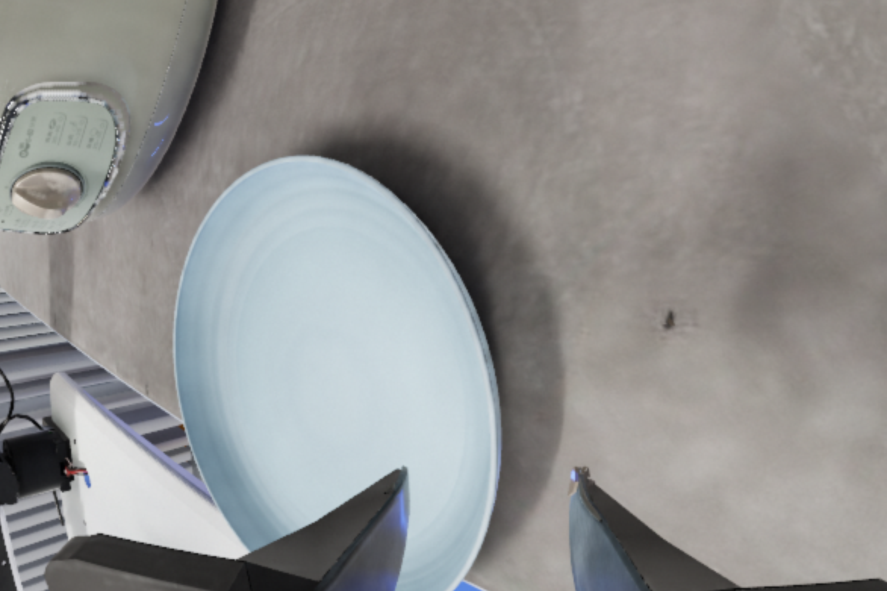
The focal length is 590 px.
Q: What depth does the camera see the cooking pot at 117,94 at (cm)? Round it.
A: About 22 cm
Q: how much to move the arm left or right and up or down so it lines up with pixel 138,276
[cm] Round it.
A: Left 24 cm, then up 2 cm
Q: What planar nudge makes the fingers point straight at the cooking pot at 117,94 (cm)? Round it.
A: Left 18 cm, then up 12 cm
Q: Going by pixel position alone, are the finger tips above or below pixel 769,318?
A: Below
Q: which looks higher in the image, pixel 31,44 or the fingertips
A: Pixel 31,44
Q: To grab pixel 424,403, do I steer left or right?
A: Left
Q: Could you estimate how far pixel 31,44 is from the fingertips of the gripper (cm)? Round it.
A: About 26 cm
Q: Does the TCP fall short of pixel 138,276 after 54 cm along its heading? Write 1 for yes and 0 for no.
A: 0
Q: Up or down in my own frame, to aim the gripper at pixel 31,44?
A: Up
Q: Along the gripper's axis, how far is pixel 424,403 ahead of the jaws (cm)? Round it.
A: About 9 cm
